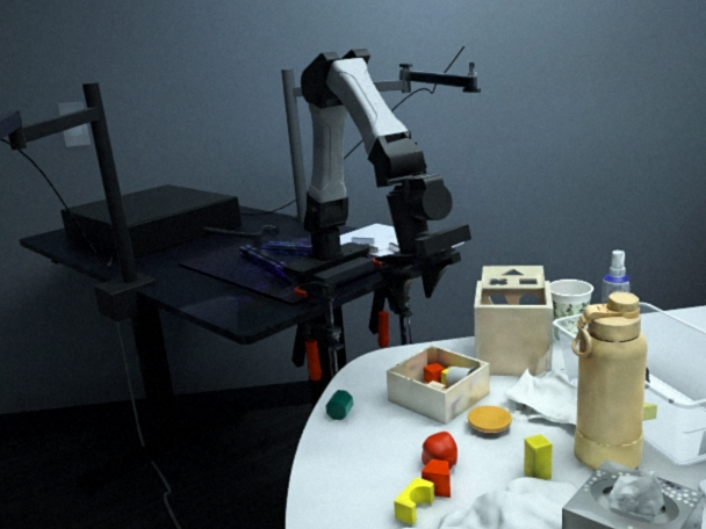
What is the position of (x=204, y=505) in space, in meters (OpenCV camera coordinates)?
(-0.458, 0.746, 2.076)

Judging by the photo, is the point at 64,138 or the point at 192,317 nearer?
the point at 192,317

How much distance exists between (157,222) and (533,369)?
1.02 metres

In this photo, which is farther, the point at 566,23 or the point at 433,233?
the point at 566,23

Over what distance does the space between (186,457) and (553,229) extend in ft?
5.04

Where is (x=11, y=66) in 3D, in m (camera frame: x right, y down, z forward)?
(-1.093, -0.632, 2.144)

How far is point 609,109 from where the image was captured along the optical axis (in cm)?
235.4

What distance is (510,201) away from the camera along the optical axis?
2.43m

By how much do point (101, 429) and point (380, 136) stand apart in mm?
1941

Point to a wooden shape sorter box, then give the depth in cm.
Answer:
[499, 337], 126.0 cm

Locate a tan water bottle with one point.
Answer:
(614, 433)

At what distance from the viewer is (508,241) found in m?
2.47

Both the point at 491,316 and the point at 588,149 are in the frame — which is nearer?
the point at 491,316

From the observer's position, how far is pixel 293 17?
217.2 cm

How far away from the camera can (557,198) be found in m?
2.44

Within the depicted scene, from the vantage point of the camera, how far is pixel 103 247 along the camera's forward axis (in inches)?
71.02

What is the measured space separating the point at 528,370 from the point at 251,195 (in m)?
1.34

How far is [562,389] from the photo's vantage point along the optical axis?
1.19 metres

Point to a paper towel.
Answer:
(530, 395)

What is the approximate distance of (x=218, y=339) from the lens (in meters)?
2.50

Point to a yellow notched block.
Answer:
(412, 498)
